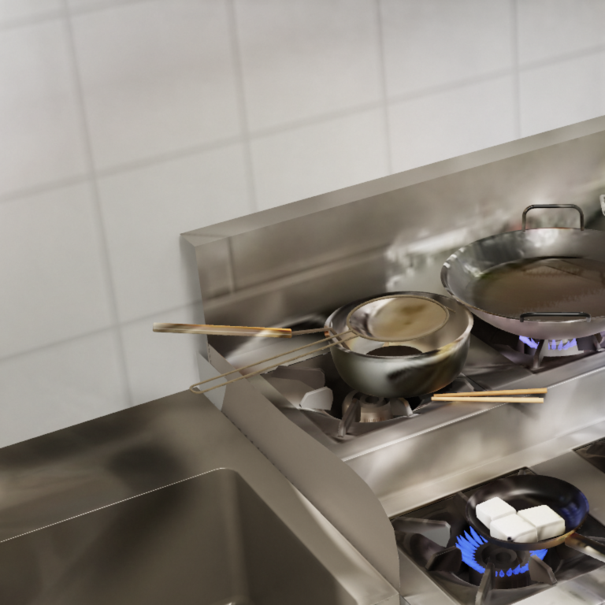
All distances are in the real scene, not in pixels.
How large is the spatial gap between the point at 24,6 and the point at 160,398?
80.9cm

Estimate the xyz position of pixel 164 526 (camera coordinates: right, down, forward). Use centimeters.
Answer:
(-24.4, 39.6, 265.6)

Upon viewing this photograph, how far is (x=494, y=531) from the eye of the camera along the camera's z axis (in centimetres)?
237.7

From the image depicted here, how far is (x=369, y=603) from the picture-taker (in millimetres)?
2272

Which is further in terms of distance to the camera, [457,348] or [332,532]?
[457,348]

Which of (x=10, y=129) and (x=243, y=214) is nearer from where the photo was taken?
(x=10, y=129)

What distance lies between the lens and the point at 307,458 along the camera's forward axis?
2.51m

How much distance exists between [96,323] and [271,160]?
44.9 cm

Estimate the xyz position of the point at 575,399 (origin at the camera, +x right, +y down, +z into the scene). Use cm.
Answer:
(48.6, 17.3, 268.0)

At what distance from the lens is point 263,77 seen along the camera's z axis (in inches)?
109.30

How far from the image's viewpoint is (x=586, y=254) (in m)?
2.96

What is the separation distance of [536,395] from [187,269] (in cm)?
70.0

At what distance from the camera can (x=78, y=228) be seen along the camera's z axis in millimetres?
2715

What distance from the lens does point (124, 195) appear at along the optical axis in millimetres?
2734

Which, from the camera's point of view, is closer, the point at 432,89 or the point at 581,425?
the point at 581,425

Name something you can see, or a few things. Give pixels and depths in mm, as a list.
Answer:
- long utensil (209,328): 2641 mm
- white tofu block (553,521): 2365 mm
- large wok (561,296): 2810 mm
- wooden chopstick (471,399): 2622 mm
- wire skimmer (391,314): 2755 mm

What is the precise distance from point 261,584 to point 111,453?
36.2 centimetres

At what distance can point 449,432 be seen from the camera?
8.448 feet
